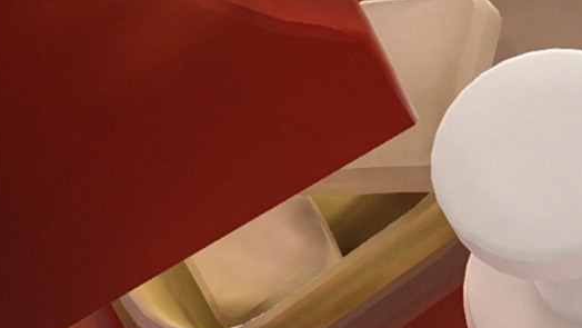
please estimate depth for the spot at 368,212 around 412 mm
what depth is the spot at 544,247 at around 222 mm
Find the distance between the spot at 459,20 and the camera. around 369 mm
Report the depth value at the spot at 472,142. around 232 mm
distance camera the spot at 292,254 around 394 mm
